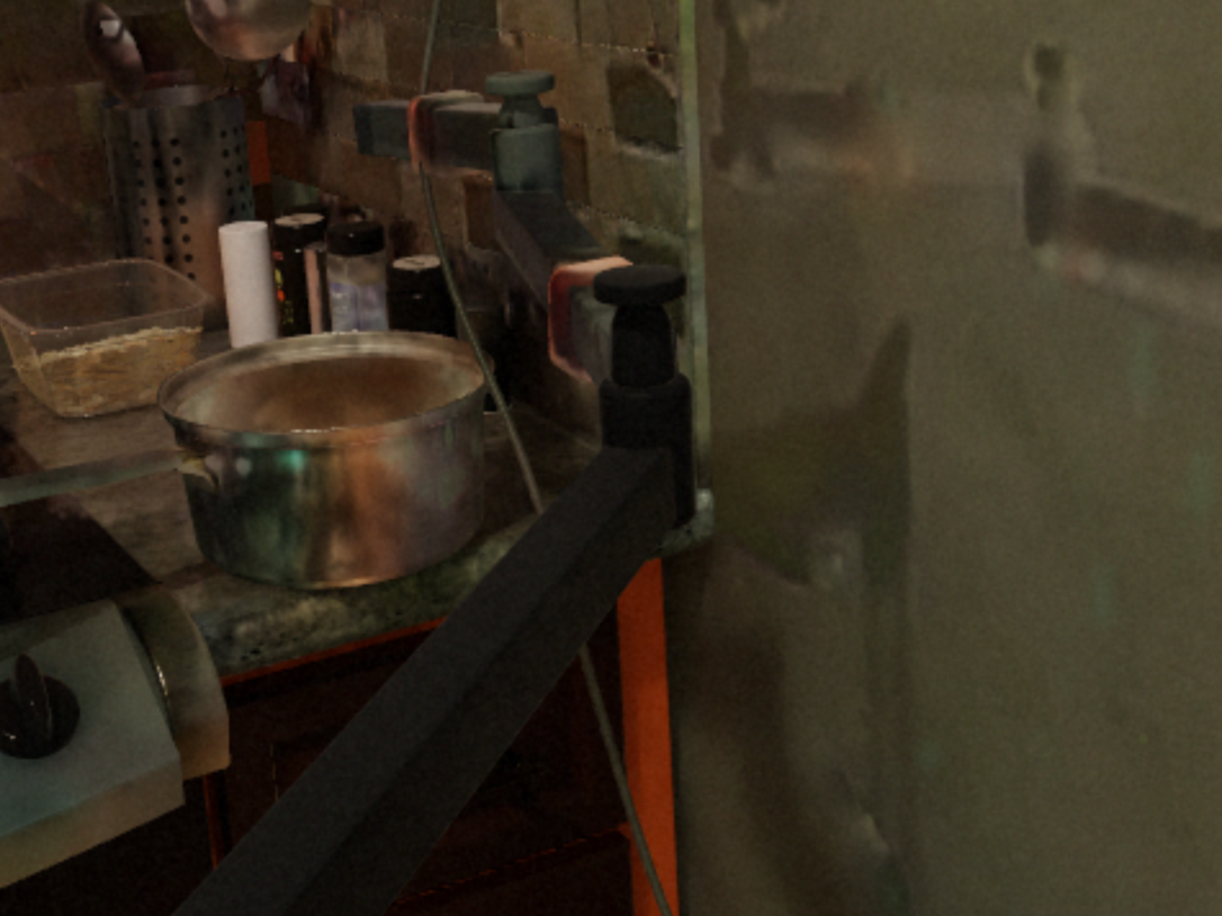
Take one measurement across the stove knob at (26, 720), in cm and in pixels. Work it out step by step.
Real size ≈ 4.4 cm
Endpoints: (2, 752), (58, 679)
Size in pixels = √((58 - 2)² + (752 - 679)²) = 92 px
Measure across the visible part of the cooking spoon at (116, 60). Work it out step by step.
Real size ≈ 8.1 cm
Endpoints: (87, 2), (136, 99)
Size in pixels = √((136 - 87)² + (99 - 2)²) = 109 px
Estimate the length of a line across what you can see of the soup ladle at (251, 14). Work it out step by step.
Real size ≈ 8.7 cm
Endpoints: (190, 25), (310, 5)
Size in pixels = √((310 - 190)² + (25 - 5)²) = 122 px
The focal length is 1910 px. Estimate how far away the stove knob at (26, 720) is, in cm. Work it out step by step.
Distance = focal length × real size / size in pixels = 1910 × 4.4 / 92 = 91.3 cm
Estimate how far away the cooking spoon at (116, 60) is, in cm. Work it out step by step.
Distance = focal length × real size / size in pixels = 1910 × 8.1 / 109 = 141.9 cm
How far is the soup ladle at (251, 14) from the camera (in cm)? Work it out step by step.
Distance = focal length × real size / size in pixels = 1910 × 8.7 / 122 = 136.2 cm
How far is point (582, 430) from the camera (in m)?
1.188
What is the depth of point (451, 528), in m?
0.990
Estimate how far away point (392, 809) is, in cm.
38.2
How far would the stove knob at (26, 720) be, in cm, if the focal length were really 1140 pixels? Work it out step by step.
Distance = focal length × real size / size in pixels = 1140 × 4.4 / 92 = 54.5 cm
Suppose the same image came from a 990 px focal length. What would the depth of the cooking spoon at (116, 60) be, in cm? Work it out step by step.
Distance = focal length × real size / size in pixels = 990 × 8.1 / 109 = 73.6 cm
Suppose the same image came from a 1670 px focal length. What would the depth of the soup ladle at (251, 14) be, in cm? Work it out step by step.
Distance = focal length × real size / size in pixels = 1670 × 8.7 / 122 = 119.1 cm
